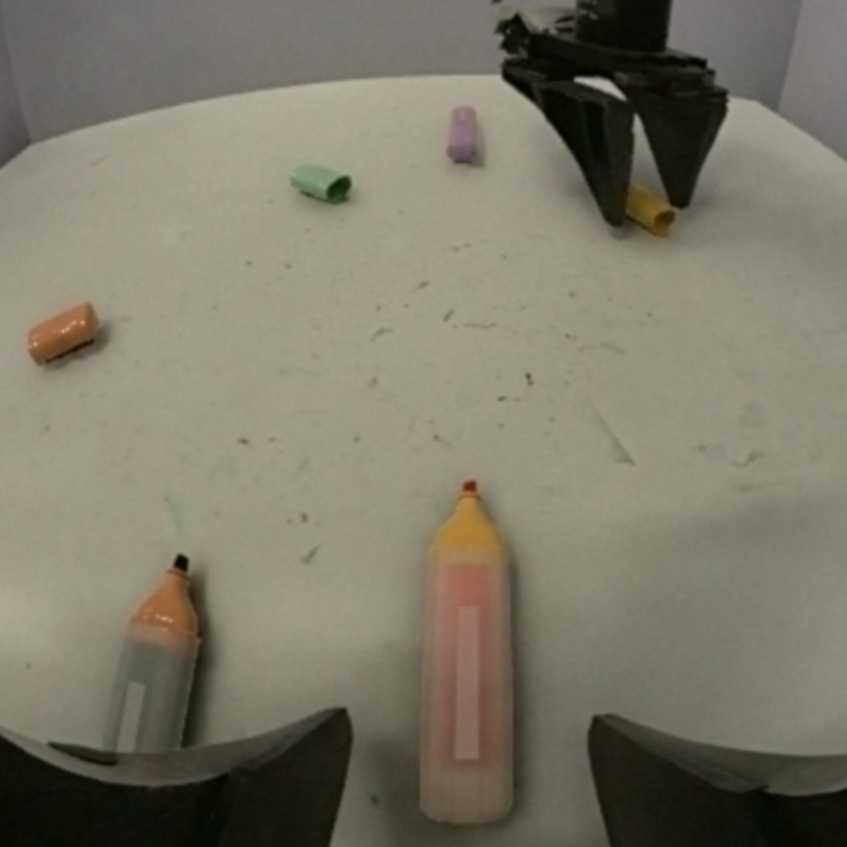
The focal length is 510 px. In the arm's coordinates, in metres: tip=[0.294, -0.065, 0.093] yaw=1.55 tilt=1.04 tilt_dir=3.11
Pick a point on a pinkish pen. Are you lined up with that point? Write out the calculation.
Pinkish pen: pixel (474, 607)
Spot straight below the gripper: (467, 711)
Error right in the picture ≈ 0.001 m
Error up in the picture ≈ 0.029 m
Picture right, in the arm's axes = (cos(yaw), sin(yaw)) = (cos(1.55), sin(1.55)) = (0.021, 1.000)
Picture up, in the arm's axes = (-sin(yaw), cos(yaw)) = (-1.000, 0.021)
Move = error right × picture right + error up × picture up = 0.001 × (0.021, 1.000) + 0.029 × (-1.000, 0.021) = (-0.029, 0.002) m
Target = tip + move = (0.294, -0.065) + (-0.029, 0.002) = (0.265, -0.063) m
Distance to move = √((-0.029)² + 0.002²) = 0.029 m
Lined up (within 0.02 m)? 0.029 ≥ 0.02, so no
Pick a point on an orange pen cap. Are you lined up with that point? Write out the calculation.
Orange pen cap: pixel (41, 339)
Spot straight below the gripper: (467, 711)
Error right in the picture ≈ -0.219 m
Error up in the picture ≈ 0.127 m
Picture right, in the arm's axes = (cos(yaw), sin(yaw)) = (cos(1.55), sin(1.55)) = (0.021, 1.000)
Picture up, in the arm's axes = (-sin(yaw), cos(yaw)) = (-1.000, 0.021)
Move = error right × picture right + error up × picture up = -0.219 × (0.021, 1.000) + 0.127 × (-1.000, 0.021) = (-0.132, -0.216) m
Target = tip + move = (0.294, -0.065) + (-0.132, -0.216) = (0.162, -0.281) m
Distance to move = √((-0.132)² + (-0.216)²) = 0.253 m
Lined up (within 0.02 m)? 0.253 ≥ 0.02, so no
